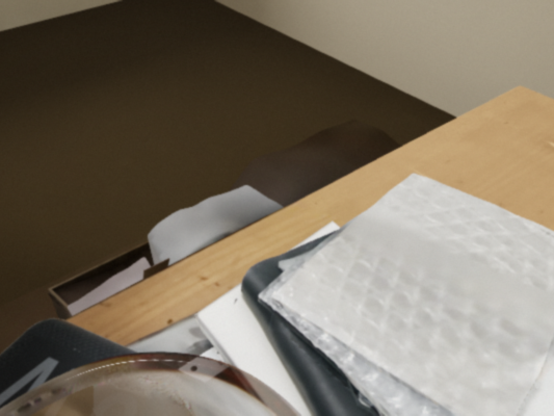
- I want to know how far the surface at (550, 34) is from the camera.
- 1.479 m
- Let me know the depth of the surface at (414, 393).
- 0.200 m
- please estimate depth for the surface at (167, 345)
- 0.286 m
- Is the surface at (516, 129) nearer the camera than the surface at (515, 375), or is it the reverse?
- the surface at (515, 375)
